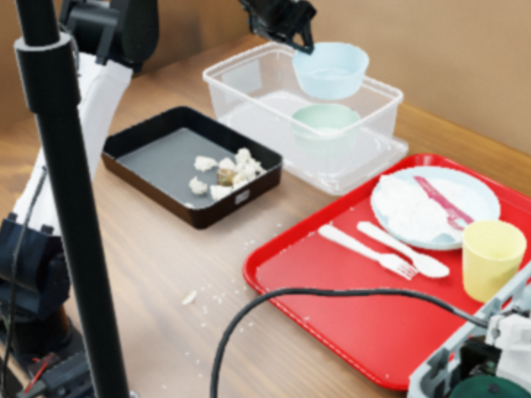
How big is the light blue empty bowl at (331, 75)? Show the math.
True size ~ 10.6 cm
Edges: (294, 71), (364, 71)
Size in pixels = 364 - 294 = 70 px
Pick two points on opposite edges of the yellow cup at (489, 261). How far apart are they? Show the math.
True size ~ 6.9 cm
Edges: (462, 261), (520, 261)
Size in pixels = 520 - 462 = 58 px
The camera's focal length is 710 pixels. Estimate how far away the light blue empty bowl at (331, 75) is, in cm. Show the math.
Distance = focal length * true size / size in pixels = 710 * 10.6 / 70 = 107.5 cm
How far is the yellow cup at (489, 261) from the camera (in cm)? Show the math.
Distance = focal length * true size / size in pixels = 710 * 6.9 / 58 = 84.5 cm
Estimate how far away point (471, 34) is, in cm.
118.9
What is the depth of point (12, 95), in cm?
126.8
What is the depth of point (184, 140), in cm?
123.0
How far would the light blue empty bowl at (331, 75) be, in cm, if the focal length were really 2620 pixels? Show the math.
Distance = focal length * true size / size in pixels = 2620 * 10.6 / 70 = 396.7 cm
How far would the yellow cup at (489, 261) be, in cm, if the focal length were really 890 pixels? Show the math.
Distance = focal length * true size / size in pixels = 890 * 6.9 / 58 = 105.9 cm
